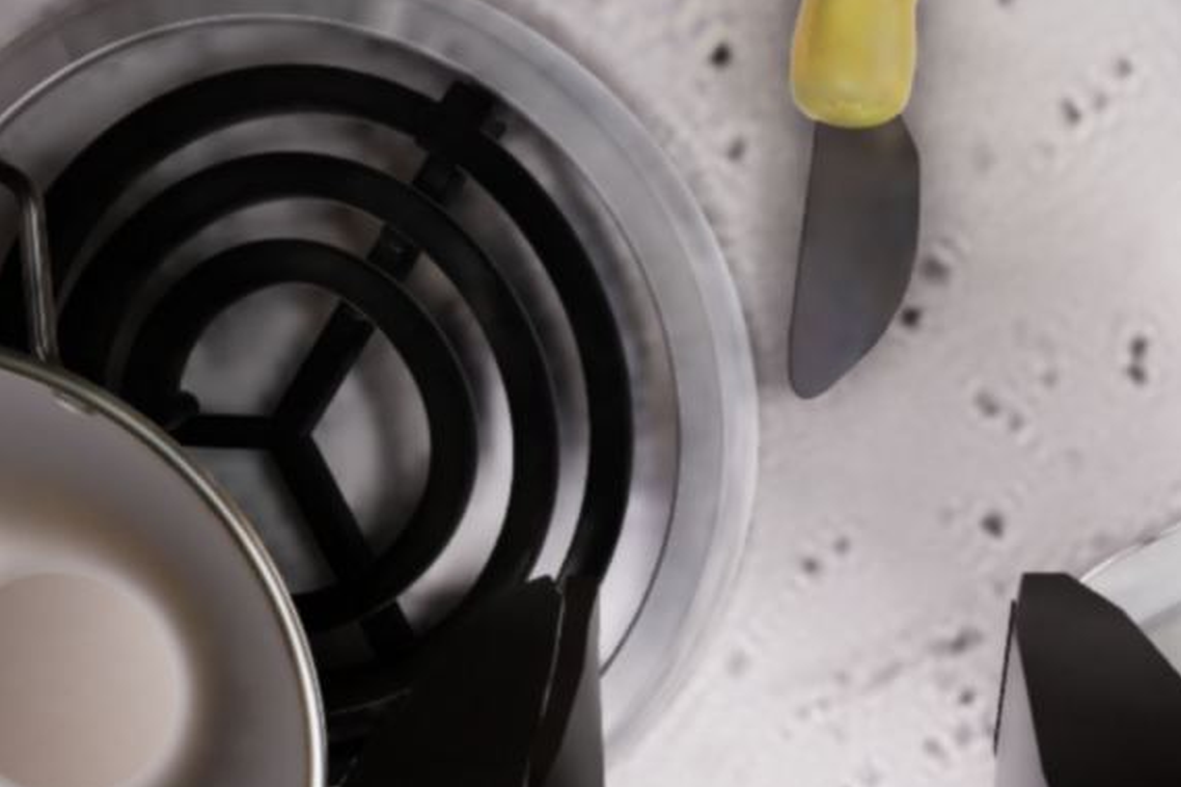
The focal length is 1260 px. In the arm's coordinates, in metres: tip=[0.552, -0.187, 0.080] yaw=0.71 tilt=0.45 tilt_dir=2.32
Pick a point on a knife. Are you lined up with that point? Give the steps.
Knife: at (849, 59)
Spot straight below the gripper: (795, 570)
Gap right in the image ≈ 0.007 m
Gap up in the image ≈ 0.072 m
Image right, in the arm's axes = (cos(yaw), sin(yaw)) = (cos(0.71), sin(0.71)) = (0.758, 0.652)
Image up, in the arm's axes = (-sin(yaw), cos(yaw)) = (-0.652, 0.758)
Move = gap right · image right + gap up · image up = 0.007 · (0.758, 0.652) + 0.072 · (-0.652, 0.758) = (-0.042, 0.059) m
Target = tip + move = (0.552, -0.187) + (-0.042, 0.059) = (0.510, -0.128) m
Length of the move = √((-0.042)² + 0.059²) = 0.072 m
Lined up (within 0.02 m)? 0.072 ≥ 0.02, so no
